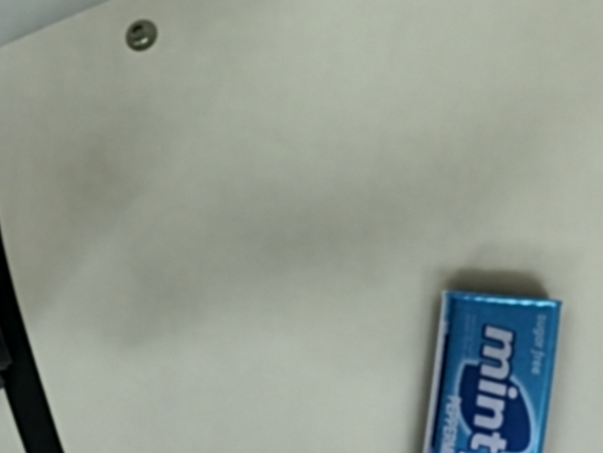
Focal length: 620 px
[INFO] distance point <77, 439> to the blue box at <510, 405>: 15 cm.
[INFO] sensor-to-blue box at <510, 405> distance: 19 cm.
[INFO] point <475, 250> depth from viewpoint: 21 cm.
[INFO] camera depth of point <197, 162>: 22 cm.
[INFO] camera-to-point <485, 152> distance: 21 cm.
